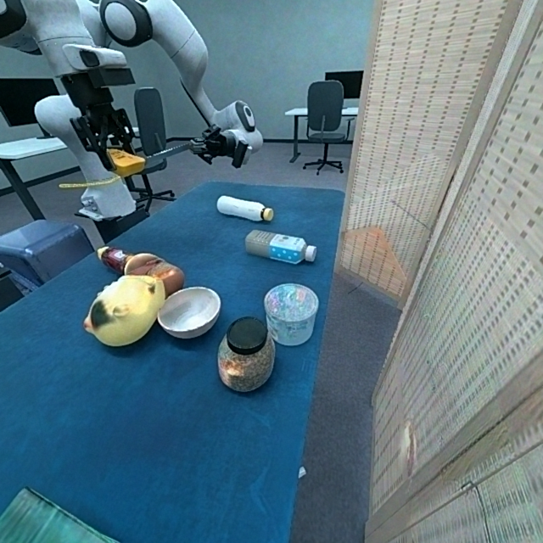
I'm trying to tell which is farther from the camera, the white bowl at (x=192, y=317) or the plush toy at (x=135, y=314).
The white bowl

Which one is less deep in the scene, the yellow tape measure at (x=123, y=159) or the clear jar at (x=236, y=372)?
The clear jar

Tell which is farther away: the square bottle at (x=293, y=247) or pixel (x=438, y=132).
Pixel (x=438, y=132)

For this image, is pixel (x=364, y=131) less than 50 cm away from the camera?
No

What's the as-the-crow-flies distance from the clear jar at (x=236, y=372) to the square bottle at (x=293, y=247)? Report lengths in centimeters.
37.5 cm

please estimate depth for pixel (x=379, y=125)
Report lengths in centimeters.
118.5 cm

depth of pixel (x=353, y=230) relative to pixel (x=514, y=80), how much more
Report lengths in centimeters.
114.2 cm

